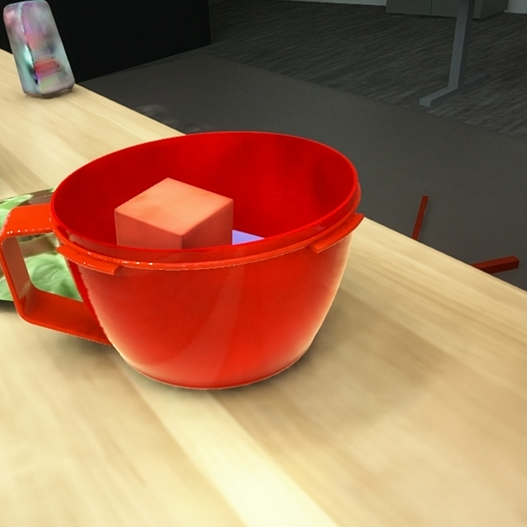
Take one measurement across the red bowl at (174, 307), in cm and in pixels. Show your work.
True size ≈ 13.7 cm
Opposite edges: (53, 194), (334, 296)
Size in the image = √((334 − 53)² + (296 − 194)²) = 299 px
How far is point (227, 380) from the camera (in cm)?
28.0
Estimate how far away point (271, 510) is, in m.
0.231
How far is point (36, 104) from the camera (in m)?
0.758
